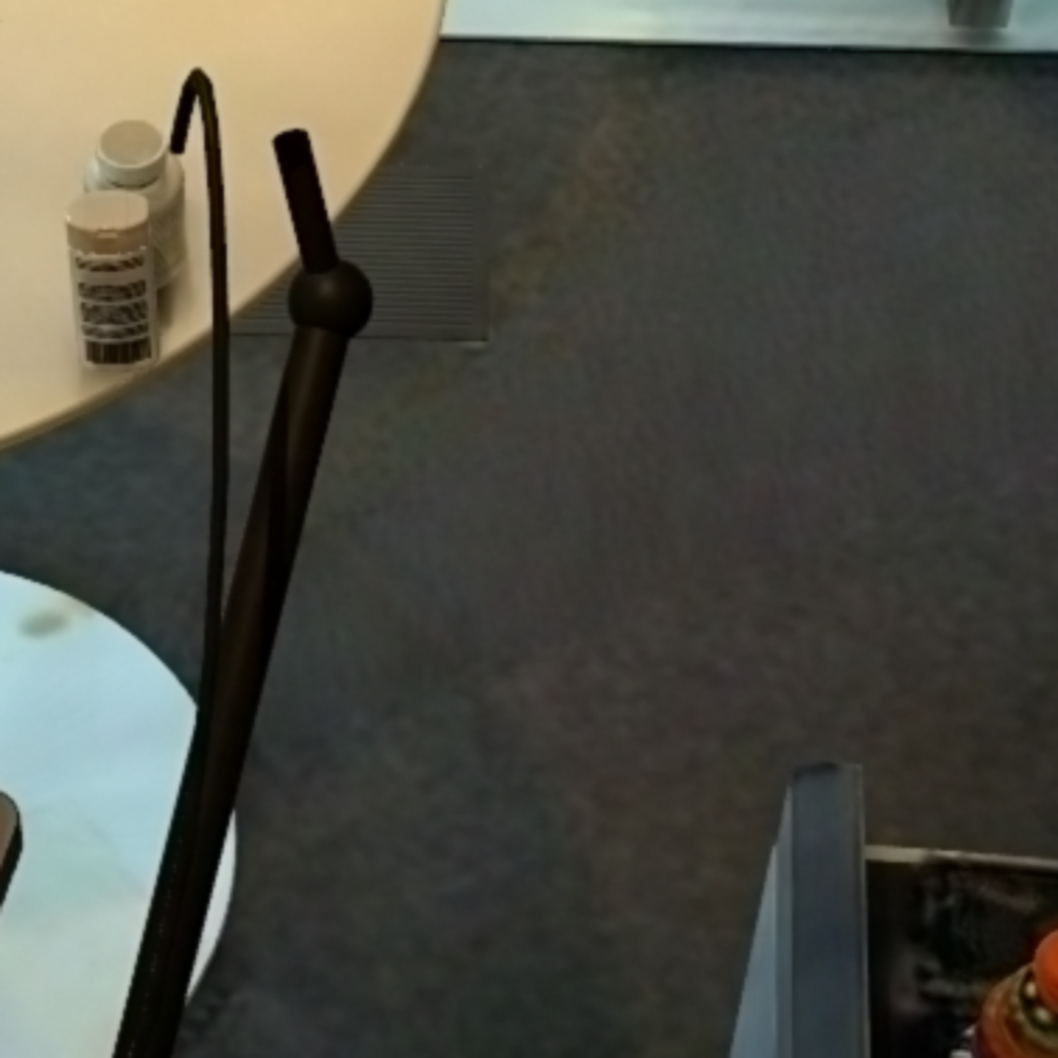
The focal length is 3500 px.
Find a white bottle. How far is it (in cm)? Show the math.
Position in the image: (130, 342)
Edges: (73, 311), (156, 304)
Apparent size = √((156 − 73)² + (311 − 304)²) = 83 px
Actual size ≈ 4.6 cm
Depth = focal length × actual size / apparent size = 3500 × 4.6 / 83 = 194.0 cm
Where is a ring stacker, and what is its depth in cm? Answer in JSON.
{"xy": [1042, 1037], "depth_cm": 230.1}
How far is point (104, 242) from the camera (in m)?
1.860
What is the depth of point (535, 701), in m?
3.074
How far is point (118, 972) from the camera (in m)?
2.883
